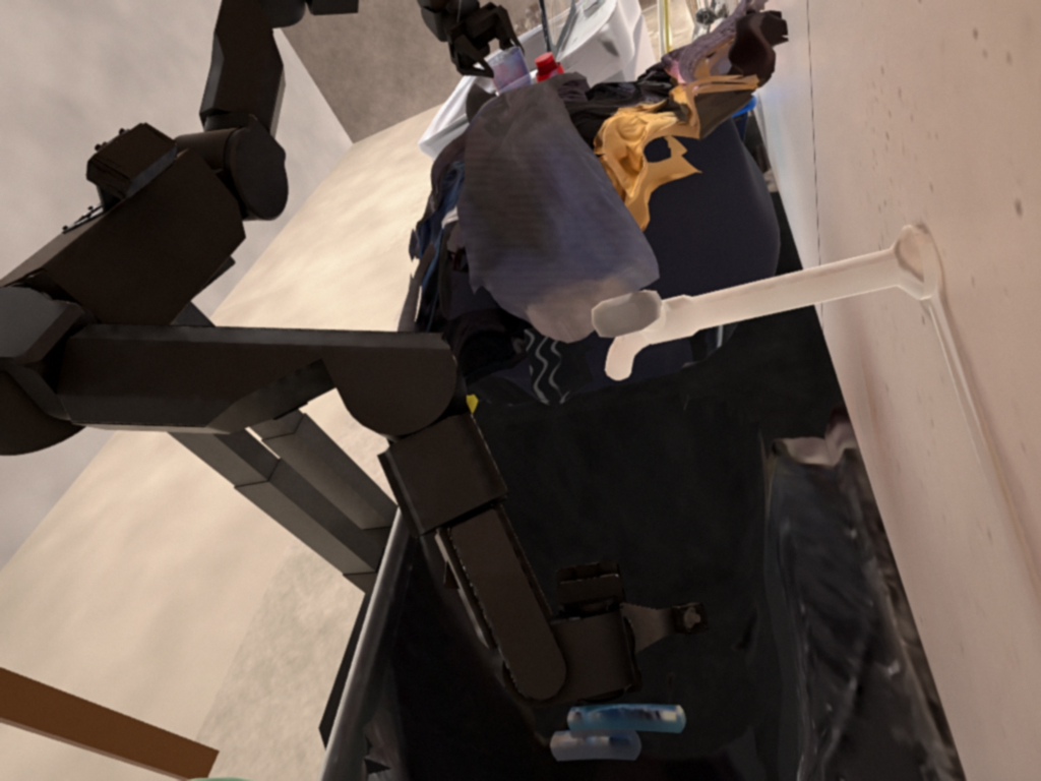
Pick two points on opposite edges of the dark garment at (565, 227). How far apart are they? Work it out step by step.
True span: about 16.2 cm
Edge pixels: (486, 288), (615, 190)
Span in pixels = sqrt((615 - 486)^2 + (288 - 190)^2) = 162 px
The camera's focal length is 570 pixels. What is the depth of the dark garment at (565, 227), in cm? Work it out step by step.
Distance from the camera = focal length * true span / span in pixels = 570 * 16.2 / 162 = 57.0 cm
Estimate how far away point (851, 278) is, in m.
0.26
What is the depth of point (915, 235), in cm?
24.5
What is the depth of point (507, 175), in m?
0.63
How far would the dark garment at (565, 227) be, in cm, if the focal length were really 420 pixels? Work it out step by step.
Distance from the camera = focal length * true span / span in pixels = 420 * 16.2 / 162 = 42.0 cm
